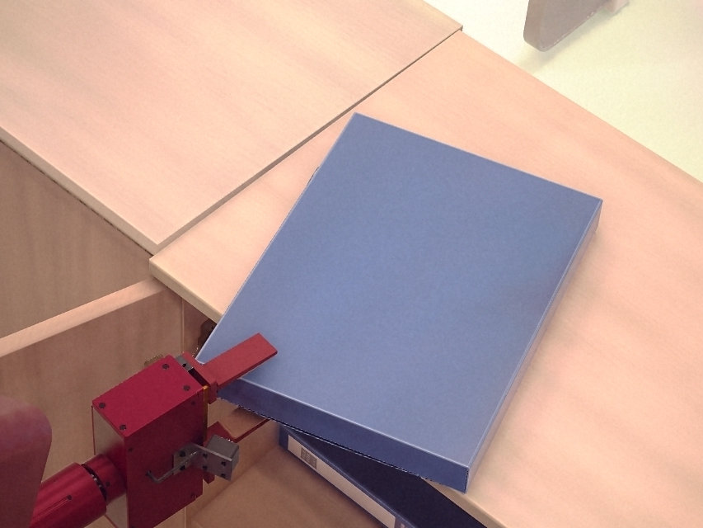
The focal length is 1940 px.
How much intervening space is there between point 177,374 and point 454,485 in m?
0.234

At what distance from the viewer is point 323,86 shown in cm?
180.5

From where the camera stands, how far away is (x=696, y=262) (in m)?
1.692

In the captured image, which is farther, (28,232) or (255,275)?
(28,232)

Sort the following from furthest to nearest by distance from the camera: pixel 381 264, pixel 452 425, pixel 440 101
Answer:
1. pixel 440 101
2. pixel 381 264
3. pixel 452 425

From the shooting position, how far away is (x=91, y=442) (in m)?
1.765

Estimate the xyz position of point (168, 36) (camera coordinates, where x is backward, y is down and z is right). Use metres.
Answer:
(-1.836, -0.214, -0.173)

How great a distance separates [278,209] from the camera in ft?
5.590

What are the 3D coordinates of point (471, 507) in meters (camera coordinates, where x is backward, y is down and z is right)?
(-1.519, 0.190, 0.094)

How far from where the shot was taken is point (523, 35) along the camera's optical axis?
2031 mm

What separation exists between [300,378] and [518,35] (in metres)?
0.687

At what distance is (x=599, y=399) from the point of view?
1587mm

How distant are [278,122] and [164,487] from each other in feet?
1.326

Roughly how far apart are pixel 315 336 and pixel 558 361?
20.7cm

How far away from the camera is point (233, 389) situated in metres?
1.546

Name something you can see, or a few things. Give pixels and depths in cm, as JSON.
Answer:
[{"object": "blue folder", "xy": [415, 244], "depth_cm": 163.5}]

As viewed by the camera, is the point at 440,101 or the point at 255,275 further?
the point at 440,101

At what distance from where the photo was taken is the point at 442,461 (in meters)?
1.497
